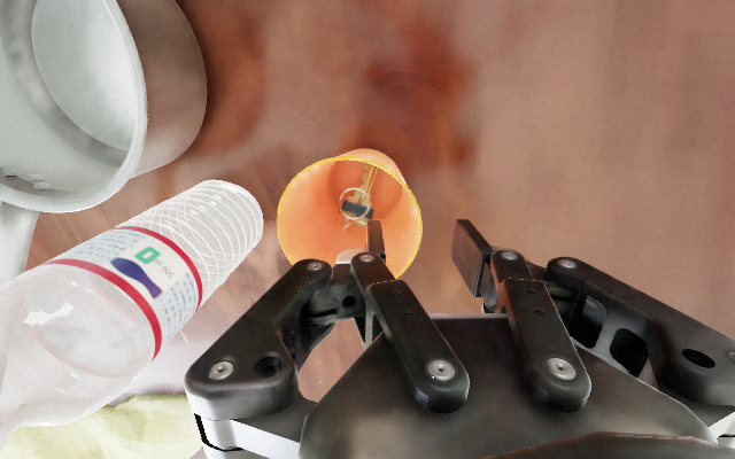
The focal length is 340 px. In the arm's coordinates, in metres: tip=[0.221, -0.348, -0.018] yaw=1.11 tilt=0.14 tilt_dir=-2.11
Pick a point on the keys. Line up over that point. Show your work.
Keys: pixel (361, 200)
Spot straight below the gripper: (413, 215)
Gap right in the picture ≈ -0.036 m
Gap up in the picture ≈ -0.007 m (measured in the arm's xy plane; from this camera angle, the point appears above the landing spot)
Picture right, in the arm's axes = (cos(yaw), sin(yaw)) = (cos(1.11), sin(1.11)) = (0.445, 0.896)
Picture up, in the arm's axes = (-sin(yaw), cos(yaw)) = (-0.896, 0.445)
Move = gap right × picture right + gap up × picture up = -0.036 × (0.445, 0.896) + (-0.007) × (-0.896, 0.445) = (-0.010, -0.035) m
Goal = tip + move = (0.221, -0.348) + (-0.010, -0.035) = (0.211, -0.383) m
Length of the move = √((-0.010)² + (-0.035)²) = 0.036 m
Lined up before the move (within 0.02 m)? 0.036 ≥ 0.02, so no
